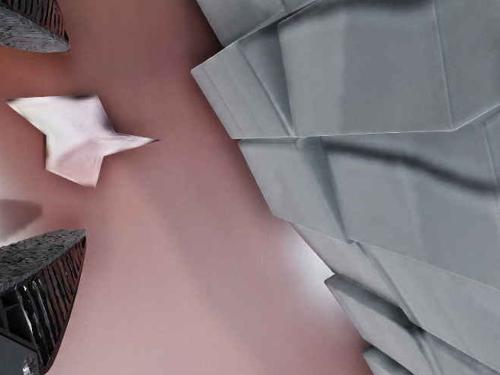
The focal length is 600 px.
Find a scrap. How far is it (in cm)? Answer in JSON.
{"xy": [66, 153], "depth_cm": 21.0}
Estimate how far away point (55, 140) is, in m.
0.21
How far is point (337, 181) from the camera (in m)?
0.17
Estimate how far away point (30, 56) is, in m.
0.21
